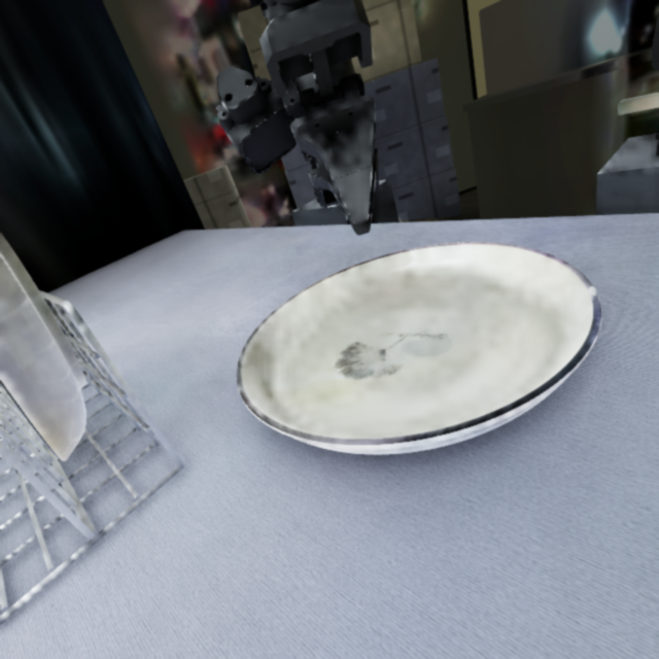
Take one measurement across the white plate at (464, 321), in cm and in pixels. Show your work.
Actual size ≈ 16.6 cm
Edge pixels: (240, 394), (601, 304)
Apparent size = √((601 − 240)² + (394 − 304)²) = 372 px
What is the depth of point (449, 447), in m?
0.16
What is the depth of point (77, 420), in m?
0.20
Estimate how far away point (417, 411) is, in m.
0.17
